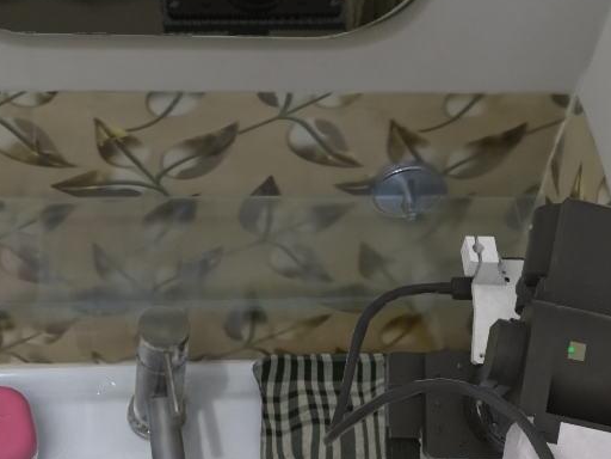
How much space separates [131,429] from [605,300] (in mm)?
602

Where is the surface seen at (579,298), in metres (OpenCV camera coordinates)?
(0.143, 0.036, 0.744)

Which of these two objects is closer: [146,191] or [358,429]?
[146,191]

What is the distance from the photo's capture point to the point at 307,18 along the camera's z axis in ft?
3.207

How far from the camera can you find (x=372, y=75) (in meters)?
1.031

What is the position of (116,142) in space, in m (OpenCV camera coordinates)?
(-0.142, -0.065, 1.054)

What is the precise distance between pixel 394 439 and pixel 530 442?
213 mm

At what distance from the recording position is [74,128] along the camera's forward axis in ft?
3.403

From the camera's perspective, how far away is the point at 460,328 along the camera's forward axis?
4.241ft

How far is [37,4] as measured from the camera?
94.0cm

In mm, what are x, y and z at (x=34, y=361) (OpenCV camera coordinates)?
(-245, 119, 1261)

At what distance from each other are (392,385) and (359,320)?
4.8cm

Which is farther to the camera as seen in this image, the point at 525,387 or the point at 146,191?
the point at 146,191

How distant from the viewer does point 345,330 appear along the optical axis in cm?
127.6

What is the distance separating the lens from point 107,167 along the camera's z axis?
1.074 metres

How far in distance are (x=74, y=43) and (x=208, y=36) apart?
9.3cm

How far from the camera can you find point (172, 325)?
1157mm

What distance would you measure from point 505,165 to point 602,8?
165 mm

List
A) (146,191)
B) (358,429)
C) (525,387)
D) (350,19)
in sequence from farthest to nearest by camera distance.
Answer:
1. (358,429)
2. (146,191)
3. (350,19)
4. (525,387)

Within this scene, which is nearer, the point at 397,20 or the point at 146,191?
the point at 397,20

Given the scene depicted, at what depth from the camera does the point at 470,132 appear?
3.574 ft

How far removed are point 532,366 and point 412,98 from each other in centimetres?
41.5

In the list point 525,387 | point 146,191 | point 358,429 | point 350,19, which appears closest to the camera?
point 525,387
